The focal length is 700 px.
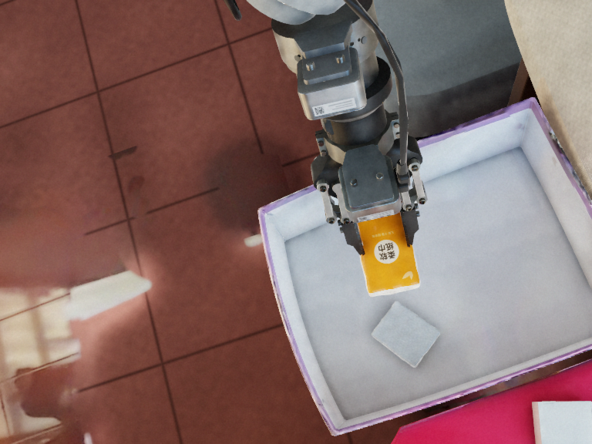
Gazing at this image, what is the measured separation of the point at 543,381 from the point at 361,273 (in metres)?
0.239

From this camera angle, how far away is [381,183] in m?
0.524

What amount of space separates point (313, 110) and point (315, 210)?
1.064 feet

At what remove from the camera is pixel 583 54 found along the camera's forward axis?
675 mm

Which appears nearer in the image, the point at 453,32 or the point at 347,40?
the point at 347,40

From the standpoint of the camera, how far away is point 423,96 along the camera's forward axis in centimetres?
110.6

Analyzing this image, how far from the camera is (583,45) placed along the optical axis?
676mm

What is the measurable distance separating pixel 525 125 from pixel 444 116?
423 millimetres

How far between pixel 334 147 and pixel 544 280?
1.131 feet

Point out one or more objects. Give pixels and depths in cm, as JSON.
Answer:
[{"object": "white block", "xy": [411, 349], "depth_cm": 74.5}]

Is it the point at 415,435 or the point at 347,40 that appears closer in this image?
the point at 347,40

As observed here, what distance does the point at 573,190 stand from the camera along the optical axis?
27.38 inches

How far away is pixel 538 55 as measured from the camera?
71.3 centimetres

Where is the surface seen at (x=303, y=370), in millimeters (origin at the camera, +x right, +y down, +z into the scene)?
(7, 142, 671)

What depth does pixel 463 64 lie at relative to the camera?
1.089m

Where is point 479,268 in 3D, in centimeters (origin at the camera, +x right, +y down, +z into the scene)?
(20.5, 5.2, 78.2)

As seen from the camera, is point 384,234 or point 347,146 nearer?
point 347,146

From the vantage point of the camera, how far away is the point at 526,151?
0.797 meters
